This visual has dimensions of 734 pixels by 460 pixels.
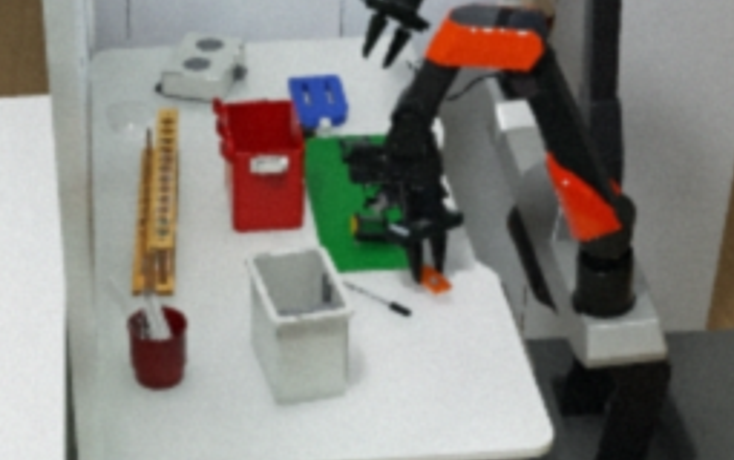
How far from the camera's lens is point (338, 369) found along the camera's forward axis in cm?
223.9

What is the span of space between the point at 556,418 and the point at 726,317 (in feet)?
2.856

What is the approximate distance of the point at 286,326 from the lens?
2.166 m

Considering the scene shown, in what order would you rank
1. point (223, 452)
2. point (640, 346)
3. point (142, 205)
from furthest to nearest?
1. point (142, 205)
2. point (640, 346)
3. point (223, 452)

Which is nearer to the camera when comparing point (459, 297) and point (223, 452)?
point (223, 452)

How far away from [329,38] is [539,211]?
2.138ft

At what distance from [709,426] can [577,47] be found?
0.758m

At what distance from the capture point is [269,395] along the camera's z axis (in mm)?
2266

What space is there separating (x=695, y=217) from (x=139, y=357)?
160.7cm

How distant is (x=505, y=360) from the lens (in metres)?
2.348

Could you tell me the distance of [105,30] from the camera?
308.4cm

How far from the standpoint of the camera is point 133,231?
2.593m

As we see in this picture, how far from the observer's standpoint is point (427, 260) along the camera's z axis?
255.1 cm

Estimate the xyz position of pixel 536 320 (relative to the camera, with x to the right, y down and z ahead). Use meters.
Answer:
(0.356, 0.191, 3.593)

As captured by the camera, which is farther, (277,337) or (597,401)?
(597,401)

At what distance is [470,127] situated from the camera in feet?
10.866

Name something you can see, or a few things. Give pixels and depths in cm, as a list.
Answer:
- blue slotted slab [338, 104]: 290.5 cm
- liner [303, 363]: 221.6 cm
- red container [260, 199]: 256.8 cm
- dark red cup [165, 372]: 224.3 cm

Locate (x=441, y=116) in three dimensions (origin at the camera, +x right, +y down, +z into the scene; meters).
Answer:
(0.143, -0.218, 3.289)
